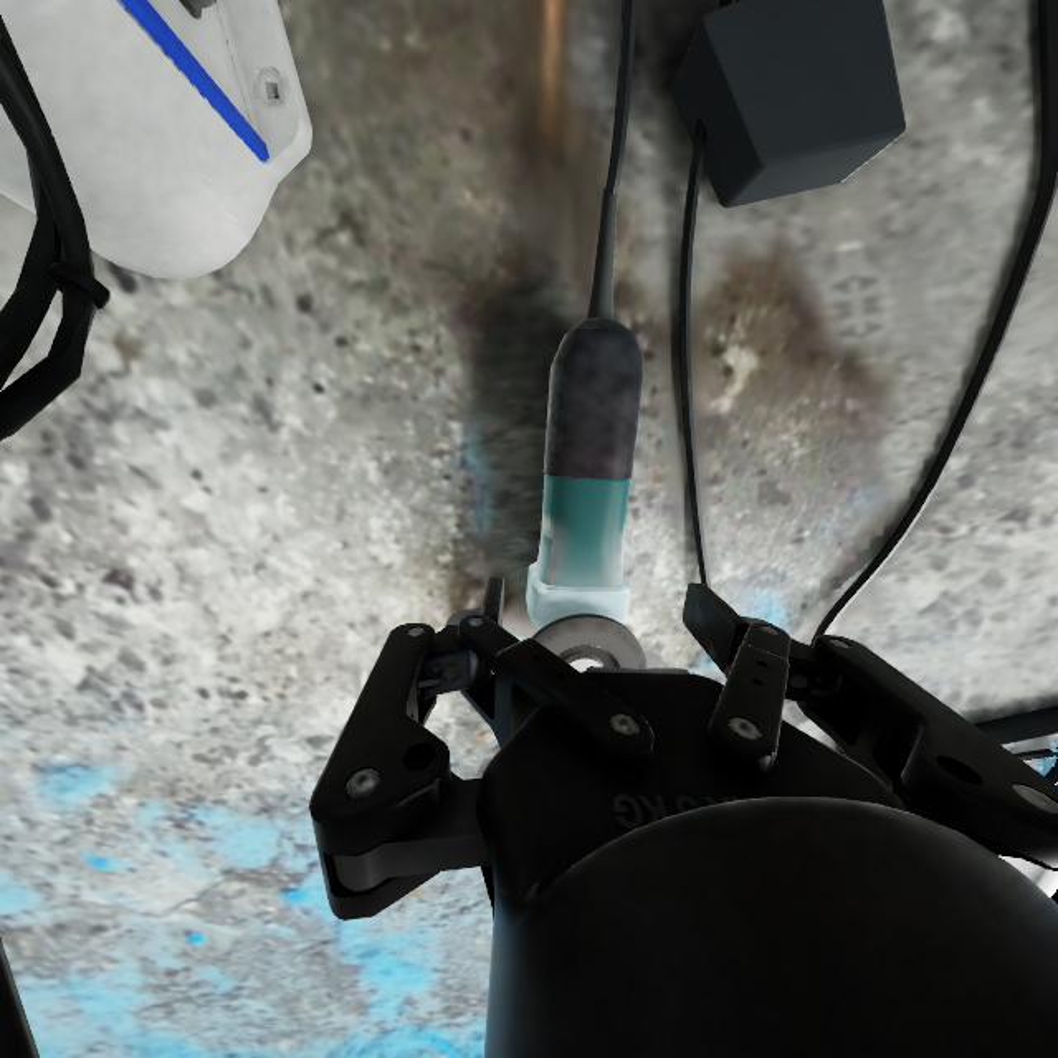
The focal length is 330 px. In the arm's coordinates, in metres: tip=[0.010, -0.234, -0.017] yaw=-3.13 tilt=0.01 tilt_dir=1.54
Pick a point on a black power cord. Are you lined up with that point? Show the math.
Black power cord: at (1047, 78)
Spot straight below the gripper: (580, 564)
Gap right in the picture ≈ 0.229 m
Gap up in the picture ≈ 0.261 m
Picture right, in the arm's axes = (cos(yaw), sin(yaw)) = (cos(-3.13), sin(-3.13)) = (-1.000, -0.012)
Picture up, in the arm's axes = (-sin(yaw), cos(yaw)) = (0.012, -1.000)
Move = gap right × picture right + gap up × picture up = 0.229 × (-1.000, -0.012) + 0.261 × (0.012, -1.000) = (-0.226, -0.264) m
Target = tip + move = (0.010, -0.234) + (-0.226, -0.264) = (-0.216, -0.498) m
Length of the move = √((-0.226)² + (-0.264)²) = 0.348 m
Lined up (within 0.02 m)? 0.348 ≥ 0.02, so no
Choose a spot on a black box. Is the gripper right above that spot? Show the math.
Black box: at (764, 121)
Spot straight below the gripper: (580, 564)
Gap right in the picture ≈ 0.070 m
Gap up in the picture ≈ 0.216 m
Picture right, in the arm's axes = (cos(yaw), sin(yaw)) = (cos(-3.13), sin(-3.13)) = (-1.000, -0.012)
Picture up, in the arm's axes = (-sin(yaw), cos(yaw)) = (0.012, -1.000)
Move = gap right × picture right + gap up × picture up = 0.070 × (-1.000, -0.012) + 0.216 × (0.012, -1.000) = (-0.067, -0.217) m
Target = tip + move = (0.010, -0.234) + (-0.067, -0.217) = (-0.057, -0.451) m
Length of the move = √((-0.067)² + (-0.217)²) = 0.227 m
Lined up (within 0.02 m)? 0.227 ≥ 0.02, so no
